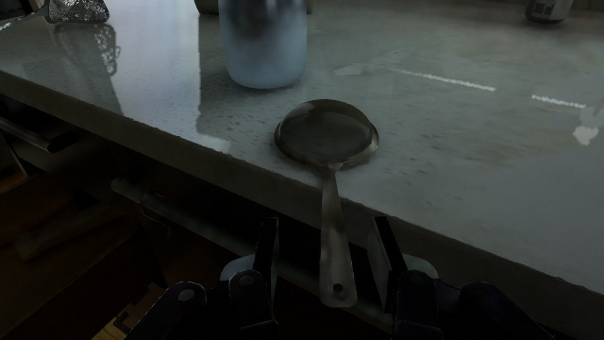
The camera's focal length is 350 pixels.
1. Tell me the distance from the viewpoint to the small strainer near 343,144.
Approx. 23.3 cm.
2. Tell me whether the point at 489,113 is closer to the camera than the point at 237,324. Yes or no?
No.
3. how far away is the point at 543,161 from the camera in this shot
Approx. 24.1 cm.
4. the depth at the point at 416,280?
Approx. 11.6 cm.
